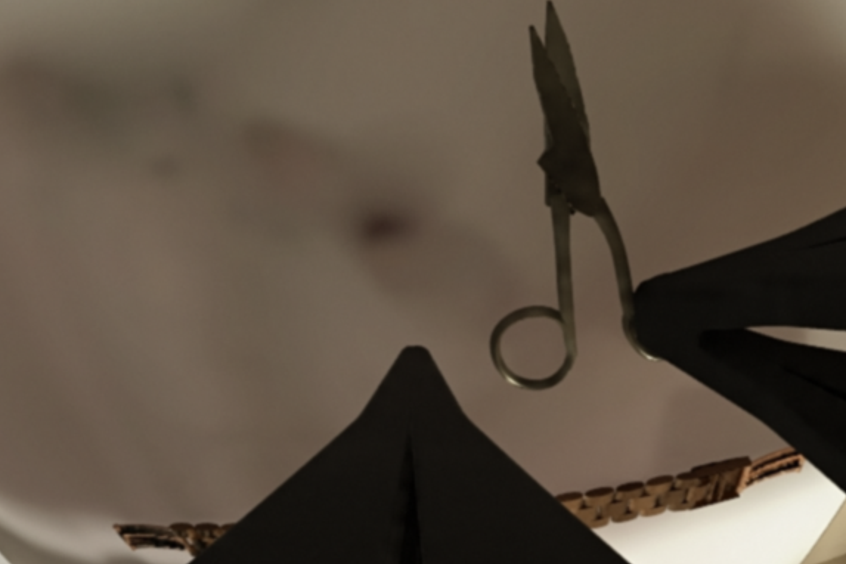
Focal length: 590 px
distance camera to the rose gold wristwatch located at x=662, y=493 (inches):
6
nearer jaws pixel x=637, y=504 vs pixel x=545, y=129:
pixel x=545, y=129
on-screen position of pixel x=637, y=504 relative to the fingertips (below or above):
below
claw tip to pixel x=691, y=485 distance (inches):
4
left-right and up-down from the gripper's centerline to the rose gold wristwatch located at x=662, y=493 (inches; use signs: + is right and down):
(3, 2)
